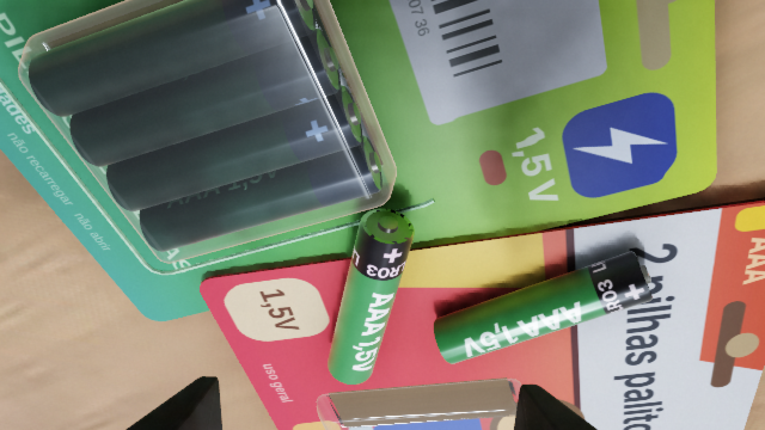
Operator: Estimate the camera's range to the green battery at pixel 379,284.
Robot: 13.1 cm
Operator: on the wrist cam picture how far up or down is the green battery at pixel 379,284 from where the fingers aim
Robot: 1.1 cm up
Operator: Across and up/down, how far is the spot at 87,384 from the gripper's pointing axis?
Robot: 7.2 cm left, 3.5 cm down
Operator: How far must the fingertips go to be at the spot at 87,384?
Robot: 9.5 cm
